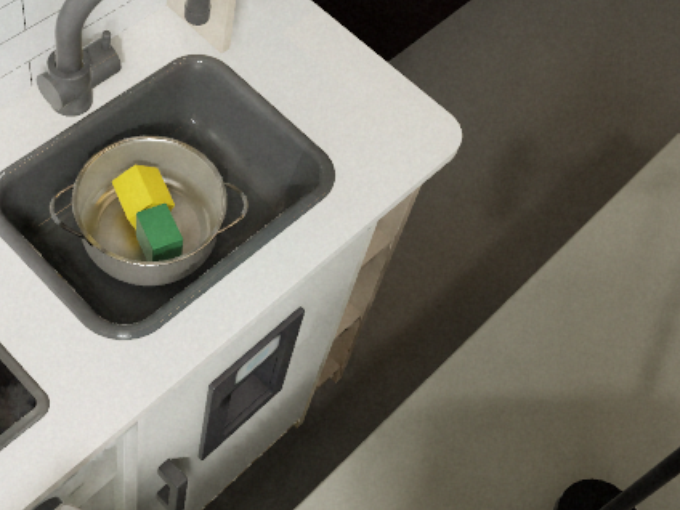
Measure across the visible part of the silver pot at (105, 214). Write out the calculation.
Actual size ≈ 12.4 cm
Edges: (94, 262), (203, 154)
Size in the image = √((203 − 94)² + (262 − 154)²) = 153 px
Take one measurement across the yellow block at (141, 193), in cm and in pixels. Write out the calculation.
Actual size ≈ 3.8 cm
Edges: (122, 203), (163, 183)
Size in the image = √((163 − 122)² + (203 − 183)²) = 46 px
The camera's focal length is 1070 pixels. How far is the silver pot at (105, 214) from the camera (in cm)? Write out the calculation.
Depth = focal length × actual size ÷ size in the image = 1070 × 12.4 ÷ 153 = 86.7 cm
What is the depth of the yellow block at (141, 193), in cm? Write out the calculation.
Depth = focal length × actual size ÷ size in the image = 1070 × 3.8 ÷ 46 = 88.4 cm
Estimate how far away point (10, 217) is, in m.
0.84
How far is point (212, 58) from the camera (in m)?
0.92
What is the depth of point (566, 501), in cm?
86.3
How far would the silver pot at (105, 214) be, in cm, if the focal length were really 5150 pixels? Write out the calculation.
Depth = focal length × actual size ÷ size in the image = 5150 × 12.4 ÷ 153 = 417.4 cm
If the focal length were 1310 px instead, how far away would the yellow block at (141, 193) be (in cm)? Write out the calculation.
Depth = focal length × actual size ÷ size in the image = 1310 × 3.8 ÷ 46 = 108.2 cm
